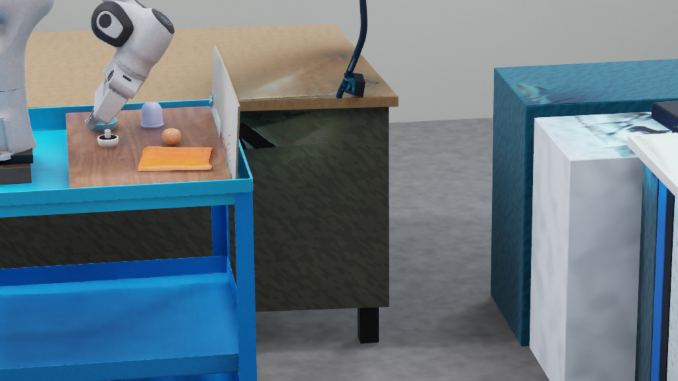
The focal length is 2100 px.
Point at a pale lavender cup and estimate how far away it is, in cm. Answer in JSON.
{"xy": [149, 116], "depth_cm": 470.4}
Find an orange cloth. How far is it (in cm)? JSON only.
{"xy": [155, 163], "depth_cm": 443.4}
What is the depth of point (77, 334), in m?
4.66
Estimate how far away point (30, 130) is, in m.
4.53
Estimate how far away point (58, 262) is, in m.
5.40
